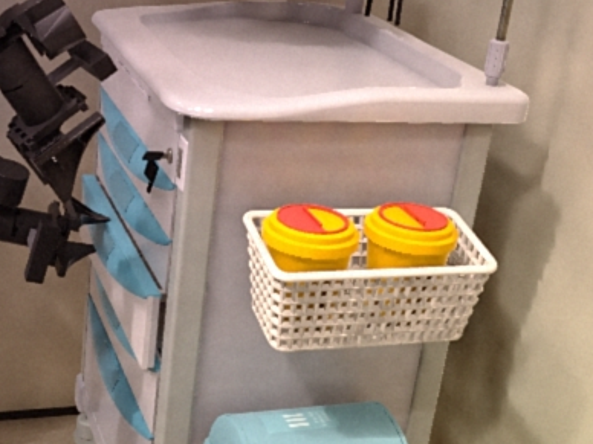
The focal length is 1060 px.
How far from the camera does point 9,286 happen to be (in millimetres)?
2166

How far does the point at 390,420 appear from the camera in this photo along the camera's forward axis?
4.899 ft

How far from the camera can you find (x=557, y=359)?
64.55 inches

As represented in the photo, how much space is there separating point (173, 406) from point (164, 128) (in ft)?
1.279

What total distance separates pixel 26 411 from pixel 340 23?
1.079 meters

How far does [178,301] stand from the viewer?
1.420 m

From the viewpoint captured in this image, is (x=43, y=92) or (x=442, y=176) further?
(x=442, y=176)

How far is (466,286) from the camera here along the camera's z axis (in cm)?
143.8

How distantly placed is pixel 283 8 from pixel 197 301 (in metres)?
0.739

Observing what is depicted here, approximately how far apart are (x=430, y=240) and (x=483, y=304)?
50.7 cm

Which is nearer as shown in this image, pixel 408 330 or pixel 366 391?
pixel 408 330

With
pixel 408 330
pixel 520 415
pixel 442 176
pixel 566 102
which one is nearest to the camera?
pixel 408 330

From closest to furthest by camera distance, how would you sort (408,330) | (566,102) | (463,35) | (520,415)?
1. (408,330)
2. (566,102)
3. (520,415)
4. (463,35)

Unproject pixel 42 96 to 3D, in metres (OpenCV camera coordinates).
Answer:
(-0.303, -0.149, 1.256)

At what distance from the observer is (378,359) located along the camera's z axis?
1590 mm

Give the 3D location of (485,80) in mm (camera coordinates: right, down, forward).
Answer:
(274, -206, 1535)

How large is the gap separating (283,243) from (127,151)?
0.388 m

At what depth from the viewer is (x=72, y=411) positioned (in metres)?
2.326

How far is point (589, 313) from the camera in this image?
1.567 meters

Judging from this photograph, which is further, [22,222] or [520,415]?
[520,415]

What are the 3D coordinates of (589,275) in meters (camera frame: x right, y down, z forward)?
(0.433, 0.079, 1.564)

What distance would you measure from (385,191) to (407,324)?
18.9cm

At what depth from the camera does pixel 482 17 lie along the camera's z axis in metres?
1.798
